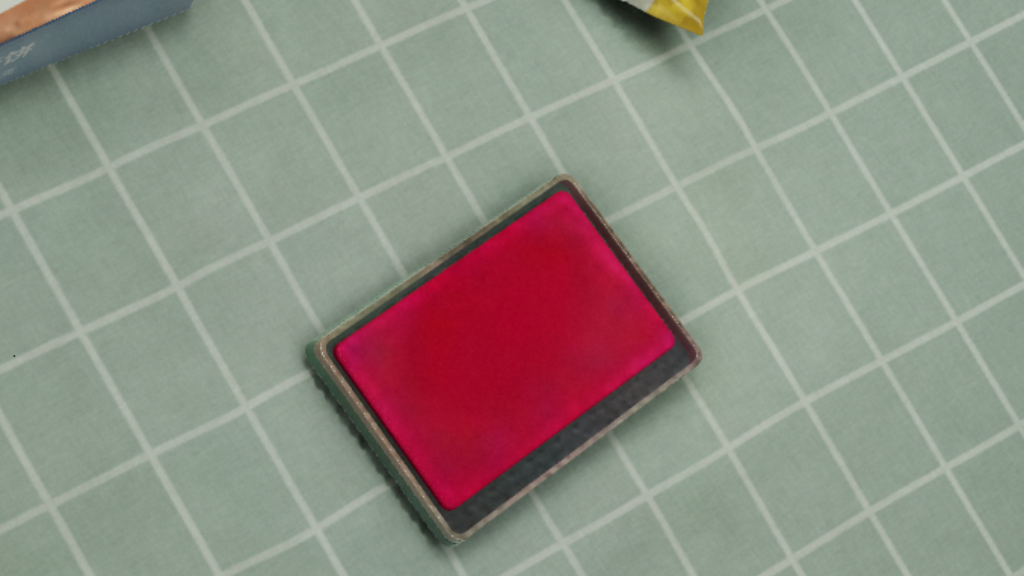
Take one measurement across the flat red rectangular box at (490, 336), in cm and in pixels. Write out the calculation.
True span ≈ 8.4 cm
Opposite edges: (433, 257), (576, 455)
Apparent span = √((576 − 433)² + (455 − 257)²) = 244 px
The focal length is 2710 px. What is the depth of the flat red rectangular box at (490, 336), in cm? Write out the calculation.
Depth = focal length × true span / apparent span = 2710 × 8.4 / 244 = 93.3 cm
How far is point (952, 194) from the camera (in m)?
1.04
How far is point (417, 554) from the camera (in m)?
0.92
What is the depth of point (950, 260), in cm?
102.9
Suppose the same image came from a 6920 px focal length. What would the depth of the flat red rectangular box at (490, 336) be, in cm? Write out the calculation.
Depth = focal length × true span / apparent span = 6920 × 8.4 / 244 = 238.2 cm
